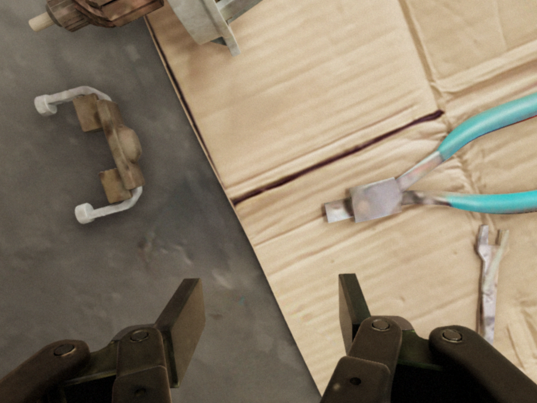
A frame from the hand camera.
How far off are the gripper fingertips from the teal handled pliers located at x=359, y=200?
A. 16 centimeters B. 2 centimeters C. 4 centimeters D. 7 centimeters

A

Please estimate the fingertips' distance from the silver open end wrench located at x=489, y=285.
A. 15 centimeters B. 23 centimeters C. 36 centimeters

B

By how much, and which way, is the motor bracket located at x=84, y=101 off to the side of the gripper?
A. left by 14 centimeters B. right by 14 centimeters

A

